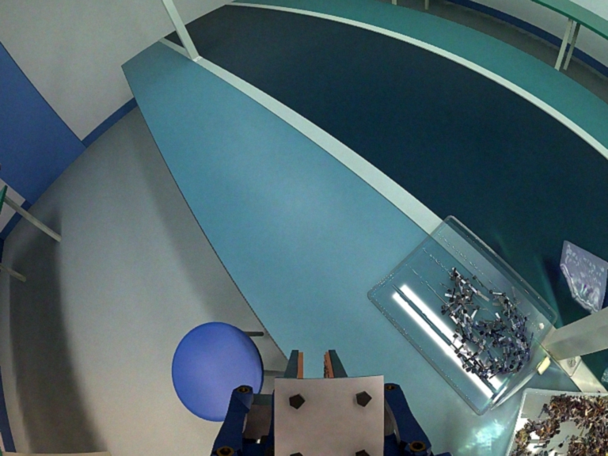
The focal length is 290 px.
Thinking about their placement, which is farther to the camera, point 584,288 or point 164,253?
point 164,253

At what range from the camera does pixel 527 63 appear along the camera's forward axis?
760 mm

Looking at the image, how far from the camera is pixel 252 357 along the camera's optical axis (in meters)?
0.76

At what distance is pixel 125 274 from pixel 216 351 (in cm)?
120.9

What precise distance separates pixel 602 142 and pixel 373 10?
121.7 cm

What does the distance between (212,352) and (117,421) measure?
1.10 metres

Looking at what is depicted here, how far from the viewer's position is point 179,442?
1.03 metres

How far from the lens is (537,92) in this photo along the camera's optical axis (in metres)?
0.67

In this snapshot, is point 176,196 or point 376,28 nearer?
point 376,28

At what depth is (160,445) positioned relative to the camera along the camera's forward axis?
1031 mm

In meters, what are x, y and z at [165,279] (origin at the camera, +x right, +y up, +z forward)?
(-0.797, -0.295, 1.513)

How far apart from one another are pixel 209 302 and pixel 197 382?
671 mm

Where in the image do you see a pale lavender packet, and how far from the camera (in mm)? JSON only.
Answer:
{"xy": [586, 264], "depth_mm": 397}

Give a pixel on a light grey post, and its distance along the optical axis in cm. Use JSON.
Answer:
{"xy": [559, 343], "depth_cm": 32.0}

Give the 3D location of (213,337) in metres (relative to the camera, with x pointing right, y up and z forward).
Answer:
(-0.278, -0.336, 0.810)

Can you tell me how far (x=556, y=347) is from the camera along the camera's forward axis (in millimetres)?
329

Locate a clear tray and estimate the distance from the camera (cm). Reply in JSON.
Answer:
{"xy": [409, 309], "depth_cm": 47.0}

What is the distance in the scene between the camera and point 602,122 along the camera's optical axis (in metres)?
0.56

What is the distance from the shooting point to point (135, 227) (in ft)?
5.84
